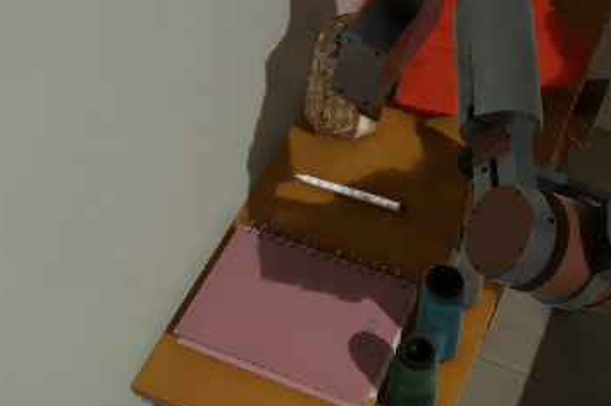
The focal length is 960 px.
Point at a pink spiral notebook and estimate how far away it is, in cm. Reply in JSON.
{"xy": [346, 339], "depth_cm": 94.3}
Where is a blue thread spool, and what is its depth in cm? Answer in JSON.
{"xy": [446, 313], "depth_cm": 86.8}
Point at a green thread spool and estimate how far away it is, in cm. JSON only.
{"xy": [412, 387], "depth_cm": 84.9}
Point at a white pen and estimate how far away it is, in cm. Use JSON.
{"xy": [370, 198], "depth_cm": 106.8}
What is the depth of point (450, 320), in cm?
87.9
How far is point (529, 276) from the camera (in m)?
0.610
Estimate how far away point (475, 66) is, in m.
0.655
